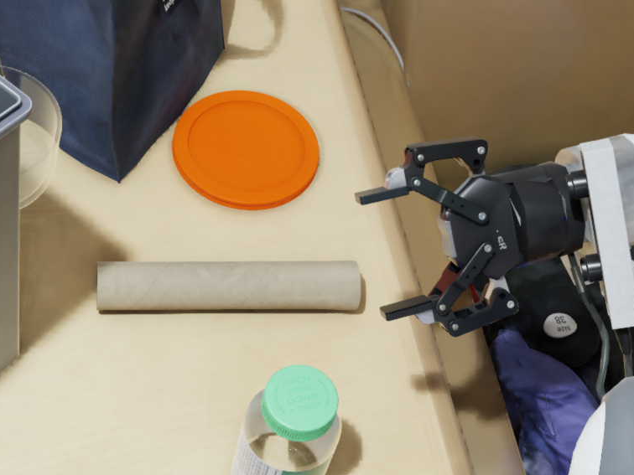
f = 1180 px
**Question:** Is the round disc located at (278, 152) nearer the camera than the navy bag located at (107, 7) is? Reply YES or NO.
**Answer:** NO

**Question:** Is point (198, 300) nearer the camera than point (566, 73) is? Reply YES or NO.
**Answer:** YES

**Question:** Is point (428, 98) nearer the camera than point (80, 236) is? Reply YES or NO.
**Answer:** NO

